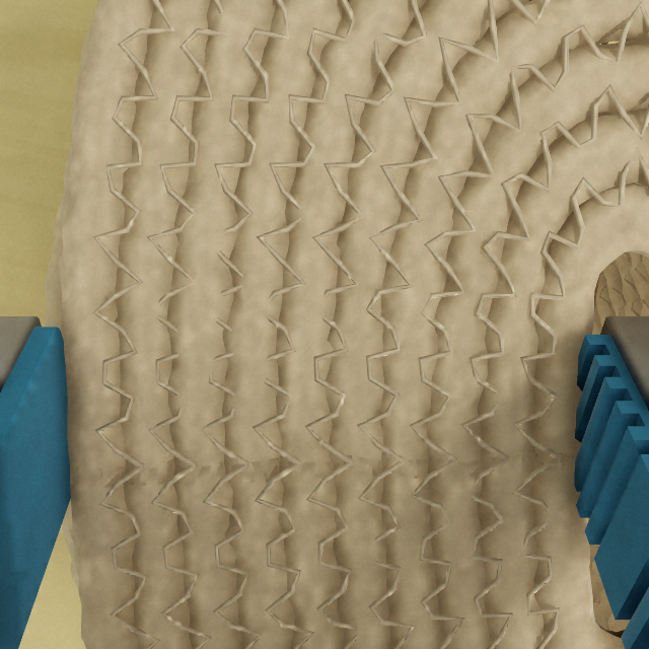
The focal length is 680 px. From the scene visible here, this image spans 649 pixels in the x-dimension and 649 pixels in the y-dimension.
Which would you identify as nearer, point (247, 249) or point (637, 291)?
point (247, 249)

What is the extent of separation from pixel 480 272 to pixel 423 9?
3.4 centimetres

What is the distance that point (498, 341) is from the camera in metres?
0.091

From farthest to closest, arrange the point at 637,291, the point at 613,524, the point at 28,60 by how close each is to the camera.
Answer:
the point at 28,60
the point at 637,291
the point at 613,524

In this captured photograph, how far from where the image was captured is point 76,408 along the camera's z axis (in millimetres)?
92

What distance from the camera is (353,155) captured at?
89 millimetres

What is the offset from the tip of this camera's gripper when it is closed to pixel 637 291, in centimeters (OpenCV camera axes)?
(8.2, -1.7, 8.1)

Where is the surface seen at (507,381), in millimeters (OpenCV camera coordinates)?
(24, 8, 91)

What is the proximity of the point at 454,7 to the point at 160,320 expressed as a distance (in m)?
0.055

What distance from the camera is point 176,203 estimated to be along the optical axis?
0.292 ft

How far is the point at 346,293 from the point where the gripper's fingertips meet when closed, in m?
0.014

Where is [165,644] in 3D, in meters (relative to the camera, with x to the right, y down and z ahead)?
(-0.022, 0.044, 0.094)

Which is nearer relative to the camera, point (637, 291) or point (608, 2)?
point (608, 2)

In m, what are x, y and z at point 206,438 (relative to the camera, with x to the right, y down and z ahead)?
(-0.016, 0.015, 0.091)

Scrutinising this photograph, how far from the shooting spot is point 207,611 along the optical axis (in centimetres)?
9.4

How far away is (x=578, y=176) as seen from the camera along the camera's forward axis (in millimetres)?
88

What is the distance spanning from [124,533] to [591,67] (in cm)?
8.7

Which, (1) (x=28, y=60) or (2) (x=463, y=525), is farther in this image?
(1) (x=28, y=60)

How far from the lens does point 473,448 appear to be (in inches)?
3.63

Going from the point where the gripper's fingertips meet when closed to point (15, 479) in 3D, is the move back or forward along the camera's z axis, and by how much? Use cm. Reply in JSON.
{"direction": "back", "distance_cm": 2.0}

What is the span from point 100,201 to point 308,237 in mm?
27

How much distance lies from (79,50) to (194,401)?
6.21 inches

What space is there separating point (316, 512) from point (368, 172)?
0.151ft

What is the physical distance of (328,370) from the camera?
9.1 cm

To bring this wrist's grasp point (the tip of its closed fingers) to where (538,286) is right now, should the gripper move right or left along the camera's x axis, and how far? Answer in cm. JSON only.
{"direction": "right", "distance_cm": 2.9}

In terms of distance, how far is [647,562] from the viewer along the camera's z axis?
0.072 meters

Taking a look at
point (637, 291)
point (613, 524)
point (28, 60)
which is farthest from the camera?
point (28, 60)
